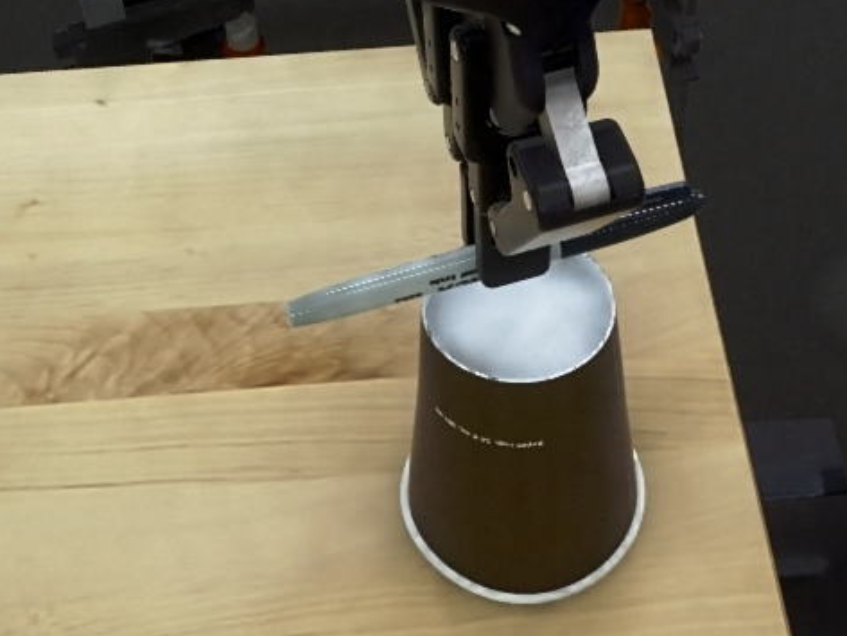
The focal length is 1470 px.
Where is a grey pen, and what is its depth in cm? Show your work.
Position in the image: (336, 297)
Edge pixels: (287, 316), (475, 262)
Span in pixels = √((475 − 287)² + (316 − 262)²) = 196 px
True span ≈ 5.9 cm
Distance = focal length × true span / span in pixels = 1470 × 5.9 / 196 = 44.2 cm
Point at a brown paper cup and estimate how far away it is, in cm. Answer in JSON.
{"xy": [544, 462], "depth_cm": 46.1}
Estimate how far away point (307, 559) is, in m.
0.52
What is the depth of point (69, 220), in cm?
63.4
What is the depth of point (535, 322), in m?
0.46
